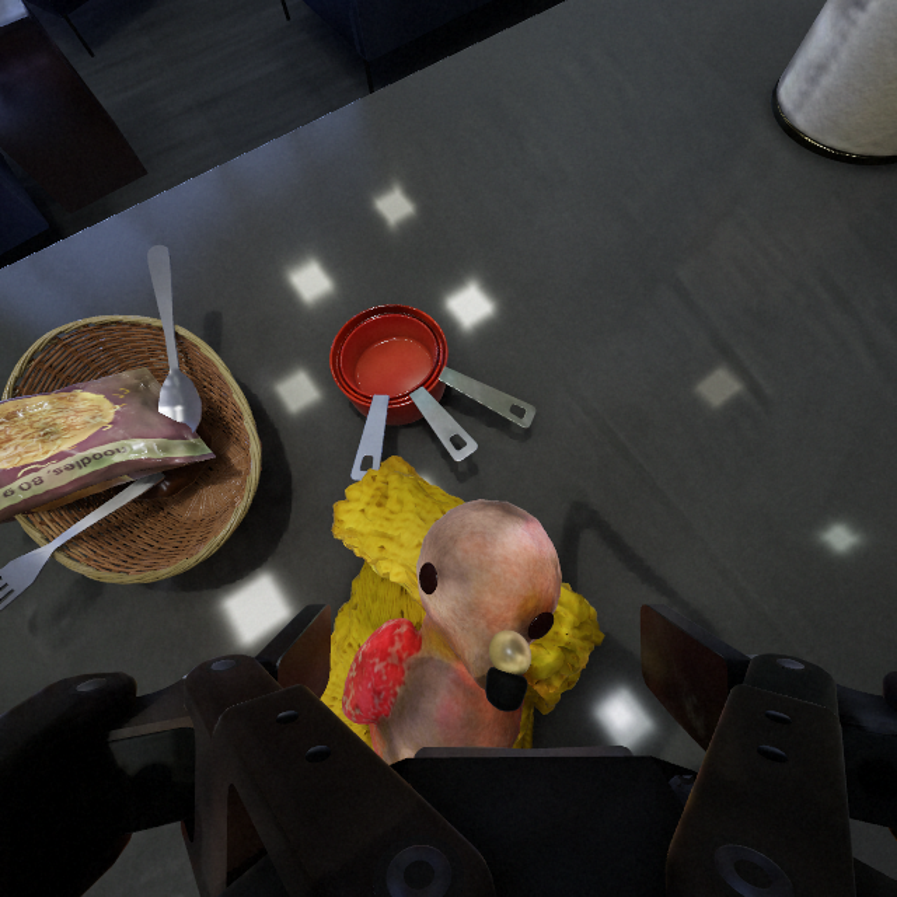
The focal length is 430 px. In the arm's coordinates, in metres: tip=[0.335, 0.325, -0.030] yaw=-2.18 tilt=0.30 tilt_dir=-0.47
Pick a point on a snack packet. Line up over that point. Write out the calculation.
Snack packet: pixel (46, 460)
Where the gripper would land: (478, 615)
Error right in the picture ≈ -0.282 m
Error up in the picture ≈ 0.096 m
Picture right, in the arm's axes = (cos(yaw), sin(yaw)) = (cos(-2.18), sin(-2.18)) = (-0.572, -0.820)
Picture up, in the arm's axes = (-sin(yaw), cos(yaw)) = (0.820, -0.572)
Move = error right × picture right + error up × picture up = -0.282 × (-0.572, -0.820) + 0.096 × (0.820, -0.572) = (0.240, 0.176) m
New position = tip + move = (0.335, 0.325) + (0.240, 0.176) = (0.575, 0.501) m
Length of the move = √(0.240² + 0.176²) = 0.298 m
Lined up before moving (within 0.02 m)? 0.298 ≥ 0.02, so no
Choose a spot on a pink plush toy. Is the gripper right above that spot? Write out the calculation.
Pink plush toy: pixel (407, 697)
Where the gripper would land: (478, 615)
Error right in the picture ≈ -0.036 m
Error up in the picture ≈ -0.040 m
Picture right, in the arm's axes = (cos(yaw), sin(yaw)) = (cos(-2.18), sin(-2.18)) = (-0.572, -0.820)
Picture up, in the arm's axes = (-sin(yaw), cos(yaw)) = (0.820, -0.572)
Move = error right × picture right + error up × picture up = -0.036 × (-0.572, -0.820) + (-0.040) × (0.820, -0.572) = (-0.012, 0.052) m
New position = tip + move = (0.335, 0.325) + (-0.012, 0.052) = (0.323, 0.377) m
Length of the move = √((-0.012)² + 0.052²) = 0.053 m
Lined up (within 0.02 m)? 0.053 ≥ 0.02, so no
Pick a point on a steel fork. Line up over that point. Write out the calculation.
Steel fork: pixel (17, 569)
Where the gripper would land: (478, 615)
Error right in the picture ≈ -0.291 m
Error up in the picture ≈ 0.026 m
Picture right, in the arm's axes = (cos(yaw), sin(yaw)) = (cos(-2.18), sin(-2.18)) = (-0.572, -0.820)
Picture up, in the arm's axes = (-sin(yaw), cos(yaw)) = (0.820, -0.572)
Move = error right × picture right + error up × picture up = -0.291 × (-0.572, -0.820) + 0.026 × (0.820, -0.572) = (0.188, 0.224) m
New position = tip + move = (0.335, 0.325) + (0.188, 0.224) = (0.523, 0.549) m
Length of the move = √(0.188² + 0.224²) = 0.292 m
Lined up before moving (within 0.02 m)? 0.292 ≥ 0.02, so no
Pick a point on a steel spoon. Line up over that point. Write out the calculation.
Steel spoon: pixel (185, 407)
Where the gripper would land: (478, 615)
Error right in the picture ≈ -0.216 m
Error up in the picture ≈ 0.145 m
Picture right, in the arm's axes = (cos(yaw), sin(yaw)) = (cos(-2.18), sin(-2.18)) = (-0.572, -0.820)
Picture up, in the arm's axes = (-sin(yaw), cos(yaw)) = (0.820, -0.572)
Move = error right × picture right + error up × picture up = -0.216 × (-0.572, -0.820) + 0.145 × (0.820, -0.572) = (0.242, 0.094) m
New position = tip + move = (0.335, 0.325) + (0.242, 0.094) = (0.577, 0.419) m
Length of the move = √(0.242² + 0.094²) = 0.260 m
Lined up before moving (within 0.02 m)? 0.260 ≥ 0.02, so no
